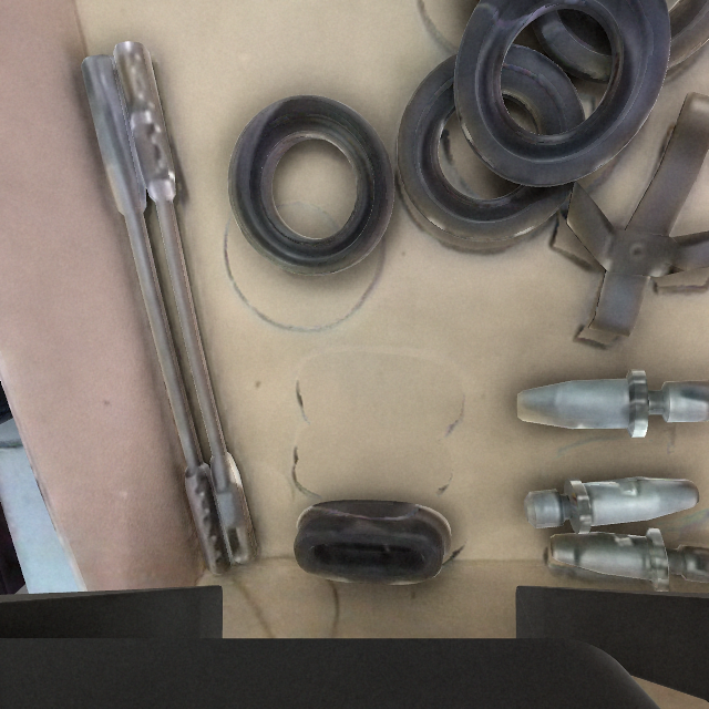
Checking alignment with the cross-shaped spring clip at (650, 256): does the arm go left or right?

right

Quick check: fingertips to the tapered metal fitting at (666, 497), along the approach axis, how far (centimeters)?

2.9 cm

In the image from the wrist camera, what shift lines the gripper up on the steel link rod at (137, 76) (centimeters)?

left: 5.9 cm and up: 12.9 cm

